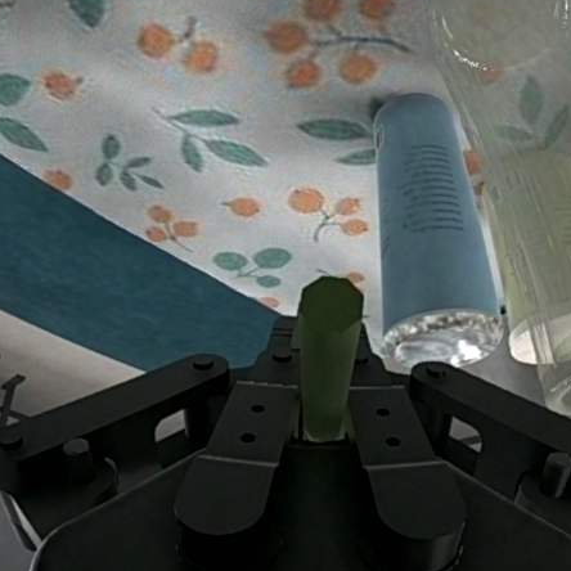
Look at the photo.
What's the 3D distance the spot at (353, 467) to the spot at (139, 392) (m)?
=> roughly 0.047 m
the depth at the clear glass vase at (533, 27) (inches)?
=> roughly 5.4 in
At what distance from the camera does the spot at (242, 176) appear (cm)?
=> roughly 33.7 cm
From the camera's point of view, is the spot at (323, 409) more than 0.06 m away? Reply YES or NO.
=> YES
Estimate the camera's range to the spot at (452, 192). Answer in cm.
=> roughly 22.1 cm
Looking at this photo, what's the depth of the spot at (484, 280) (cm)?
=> roughly 19.9 cm
